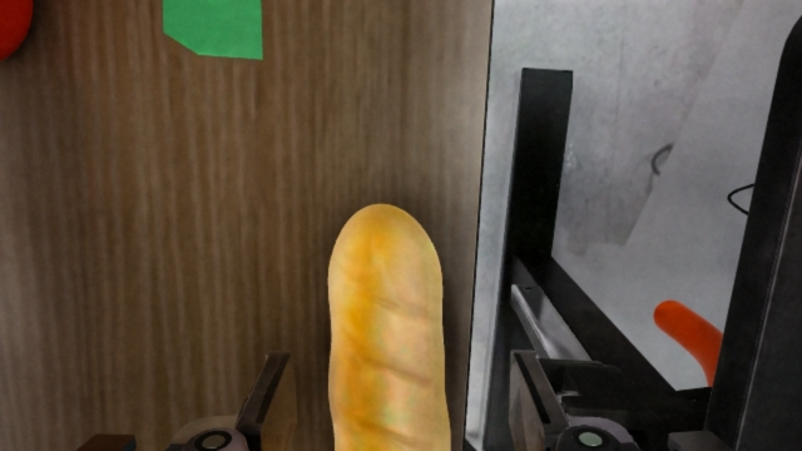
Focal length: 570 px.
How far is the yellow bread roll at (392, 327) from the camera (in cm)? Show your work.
Physical span ≈ 2.8 cm
Endpoints: (332, 331), (442, 325)
Span in pixels = √((442 − 332)² + (331 − 325)²) = 110 px
Distance = focal length × physical span / span in pixels = 570 × 2.8 / 110 = 14.5 cm
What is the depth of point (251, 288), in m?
0.159
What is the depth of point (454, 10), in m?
0.141
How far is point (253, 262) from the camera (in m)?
0.157
